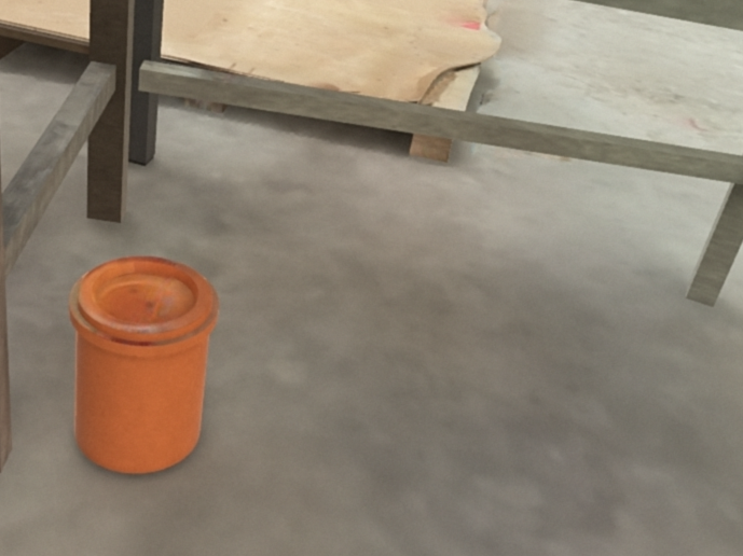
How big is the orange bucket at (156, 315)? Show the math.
Real span ~ 25.7 cm
Edges: (143, 256), (143, 473)
Span in pixels = 473 - 256 = 217 px
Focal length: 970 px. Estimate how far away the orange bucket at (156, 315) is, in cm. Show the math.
Depth = focal length * real span / span in pixels = 970 * 25.7 / 217 = 114.9 cm
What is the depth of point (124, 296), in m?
1.102
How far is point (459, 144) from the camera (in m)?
2.082
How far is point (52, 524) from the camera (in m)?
1.077
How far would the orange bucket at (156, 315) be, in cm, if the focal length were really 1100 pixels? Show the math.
Depth = focal length * real span / span in pixels = 1100 * 25.7 / 217 = 130.3 cm
